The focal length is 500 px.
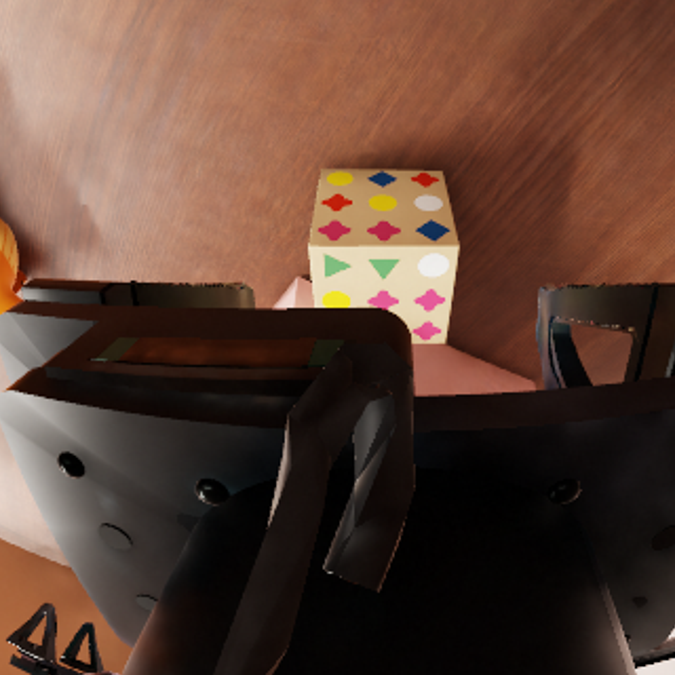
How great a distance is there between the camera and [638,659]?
0.098 m

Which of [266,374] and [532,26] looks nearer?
[266,374]

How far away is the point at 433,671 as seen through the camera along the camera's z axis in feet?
0.099

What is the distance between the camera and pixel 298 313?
2.81 inches

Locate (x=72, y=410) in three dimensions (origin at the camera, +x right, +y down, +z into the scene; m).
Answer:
(-0.031, 0.010, 0.055)

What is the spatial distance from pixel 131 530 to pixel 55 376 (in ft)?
0.076

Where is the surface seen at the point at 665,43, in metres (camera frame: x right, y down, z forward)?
(0.141, -0.120, 0.154)

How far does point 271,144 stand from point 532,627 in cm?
20.9

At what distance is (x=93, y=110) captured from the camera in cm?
19.7

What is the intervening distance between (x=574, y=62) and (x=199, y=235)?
0.649ft

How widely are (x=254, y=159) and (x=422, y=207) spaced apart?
8.1 centimetres

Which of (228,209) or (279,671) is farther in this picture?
(228,209)

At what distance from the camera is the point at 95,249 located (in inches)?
10.30

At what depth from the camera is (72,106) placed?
196 mm

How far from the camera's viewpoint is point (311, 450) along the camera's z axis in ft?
0.093

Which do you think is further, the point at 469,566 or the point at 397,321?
the point at 397,321

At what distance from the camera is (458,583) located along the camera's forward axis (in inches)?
1.49
